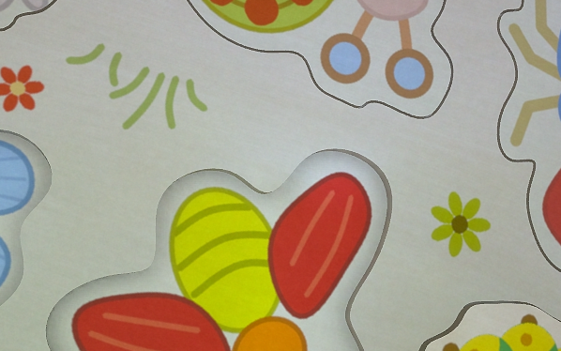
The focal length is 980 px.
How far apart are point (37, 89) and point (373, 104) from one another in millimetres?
68

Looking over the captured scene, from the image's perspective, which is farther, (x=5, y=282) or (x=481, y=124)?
(x=481, y=124)

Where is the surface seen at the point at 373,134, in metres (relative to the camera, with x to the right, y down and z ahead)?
(0.019, -0.008, 0.201)

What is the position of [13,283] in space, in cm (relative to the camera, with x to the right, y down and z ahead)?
(-5.0, 2.0, 18.5)

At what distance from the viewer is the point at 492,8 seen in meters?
0.211

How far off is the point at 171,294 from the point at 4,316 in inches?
1.24

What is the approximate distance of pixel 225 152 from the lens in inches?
7.64

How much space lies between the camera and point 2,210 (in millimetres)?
187

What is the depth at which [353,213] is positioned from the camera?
0.202 meters

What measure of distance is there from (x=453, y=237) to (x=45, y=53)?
90 millimetres

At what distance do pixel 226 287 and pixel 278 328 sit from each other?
1.3 cm

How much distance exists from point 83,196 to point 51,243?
0.035ft

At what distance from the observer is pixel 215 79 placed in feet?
0.641

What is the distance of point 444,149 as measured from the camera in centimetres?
20.4

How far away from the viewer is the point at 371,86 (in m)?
0.202

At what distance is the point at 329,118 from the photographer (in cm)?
20.0

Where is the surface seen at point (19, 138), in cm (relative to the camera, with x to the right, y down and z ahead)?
(-5.0, -0.7, 18.9)

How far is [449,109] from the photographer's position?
0.206 m
